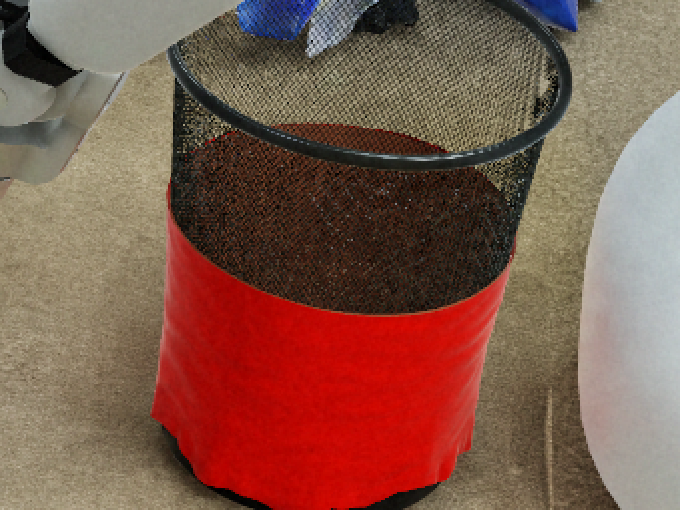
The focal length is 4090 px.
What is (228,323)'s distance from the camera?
2348 millimetres

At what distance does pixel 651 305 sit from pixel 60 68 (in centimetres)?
38.9

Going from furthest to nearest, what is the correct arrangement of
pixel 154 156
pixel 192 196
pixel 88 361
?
pixel 154 156
pixel 88 361
pixel 192 196

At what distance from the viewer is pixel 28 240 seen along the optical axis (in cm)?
262.7

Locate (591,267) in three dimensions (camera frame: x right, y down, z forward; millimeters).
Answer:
(151, 8, 2459)

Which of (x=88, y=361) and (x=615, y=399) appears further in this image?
(x=88, y=361)

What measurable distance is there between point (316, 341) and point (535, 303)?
348mm

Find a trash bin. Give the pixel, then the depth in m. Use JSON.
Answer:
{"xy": [387, 333], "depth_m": 2.327}

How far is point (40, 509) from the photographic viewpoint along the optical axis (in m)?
2.39

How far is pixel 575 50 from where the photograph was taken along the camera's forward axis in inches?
115.47

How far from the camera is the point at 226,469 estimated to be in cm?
240.0

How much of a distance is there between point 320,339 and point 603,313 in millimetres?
181

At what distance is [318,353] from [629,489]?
0.20 metres

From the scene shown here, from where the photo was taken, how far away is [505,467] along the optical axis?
8.165ft

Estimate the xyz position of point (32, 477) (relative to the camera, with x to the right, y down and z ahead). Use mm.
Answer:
(-181, 131, 2414)

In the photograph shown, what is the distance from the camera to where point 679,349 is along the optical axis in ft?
7.59

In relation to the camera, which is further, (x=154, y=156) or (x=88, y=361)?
(x=154, y=156)

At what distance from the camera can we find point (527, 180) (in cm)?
233.6
